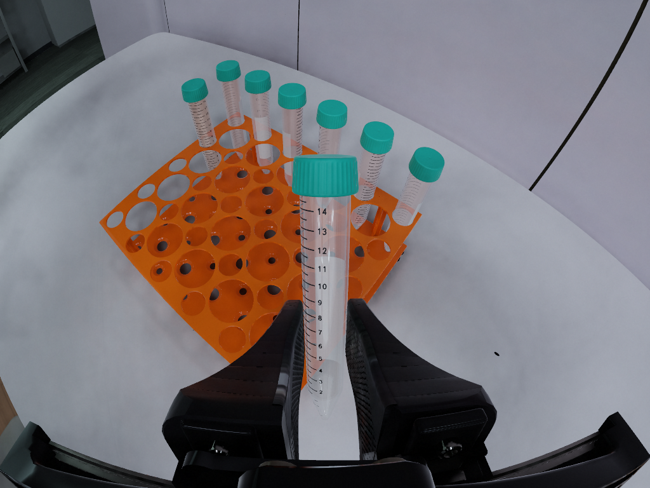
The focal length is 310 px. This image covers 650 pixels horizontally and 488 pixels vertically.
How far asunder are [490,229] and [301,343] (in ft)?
0.90

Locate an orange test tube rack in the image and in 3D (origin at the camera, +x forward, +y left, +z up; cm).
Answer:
(221, 311), at (23.5, 8.2, -5.3)

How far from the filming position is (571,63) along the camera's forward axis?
0.21 m

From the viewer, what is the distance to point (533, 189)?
1.113 feet

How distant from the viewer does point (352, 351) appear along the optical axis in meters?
0.10

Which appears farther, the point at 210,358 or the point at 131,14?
the point at 131,14

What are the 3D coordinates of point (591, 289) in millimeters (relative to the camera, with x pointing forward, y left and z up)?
(271, -311, -53)

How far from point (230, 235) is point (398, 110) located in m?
0.29

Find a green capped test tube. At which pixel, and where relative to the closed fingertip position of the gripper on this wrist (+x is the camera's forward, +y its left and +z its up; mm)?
[198, 114], offset (106, 103, 135)

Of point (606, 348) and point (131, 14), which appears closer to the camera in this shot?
point (606, 348)

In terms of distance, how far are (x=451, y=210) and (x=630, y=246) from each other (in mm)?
275

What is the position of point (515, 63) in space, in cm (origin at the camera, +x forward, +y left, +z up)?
(25.5, -20.5, 19.4)

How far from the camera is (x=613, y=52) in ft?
0.56

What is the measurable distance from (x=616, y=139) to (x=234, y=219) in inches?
16.27

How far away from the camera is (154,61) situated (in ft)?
1.51

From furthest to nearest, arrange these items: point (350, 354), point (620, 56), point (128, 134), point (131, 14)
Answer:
1. point (131, 14)
2. point (128, 134)
3. point (620, 56)
4. point (350, 354)

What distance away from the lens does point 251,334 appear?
0.23m

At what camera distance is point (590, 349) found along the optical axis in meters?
0.23

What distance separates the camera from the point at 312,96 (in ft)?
1.30
